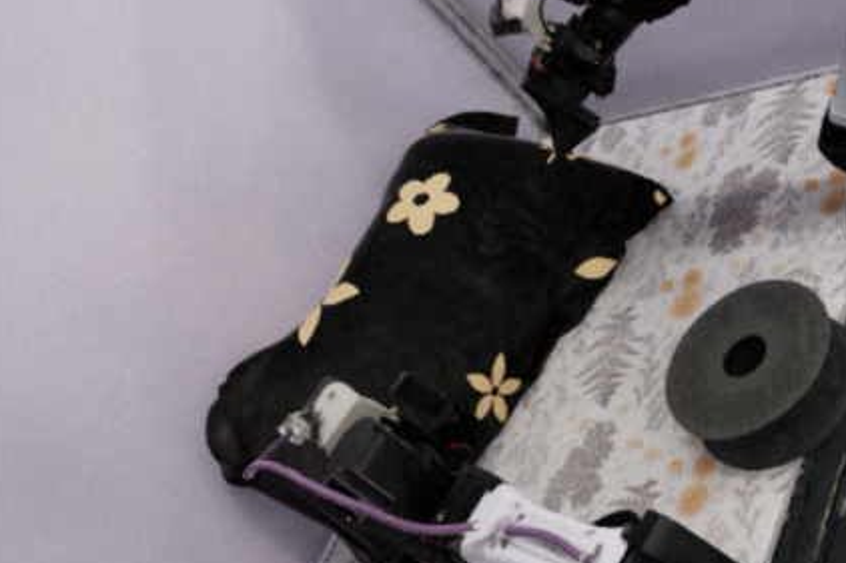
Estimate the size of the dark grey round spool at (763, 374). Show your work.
Real size ≈ 18.6 cm
Edges: (700, 438), (827, 311)
Size in the image = √((827 − 700)² + (438 − 311)²) = 180 px
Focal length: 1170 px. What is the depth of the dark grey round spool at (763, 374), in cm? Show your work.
Distance from the camera = focal length × real size / size in the image = 1170 × 18.6 / 180 = 120.9 cm
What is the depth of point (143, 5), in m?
1.548
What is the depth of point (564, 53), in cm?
129.5
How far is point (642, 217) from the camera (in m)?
1.625
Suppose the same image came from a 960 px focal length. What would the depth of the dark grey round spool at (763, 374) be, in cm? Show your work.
Distance from the camera = focal length × real size / size in the image = 960 × 18.6 / 180 = 99.2 cm
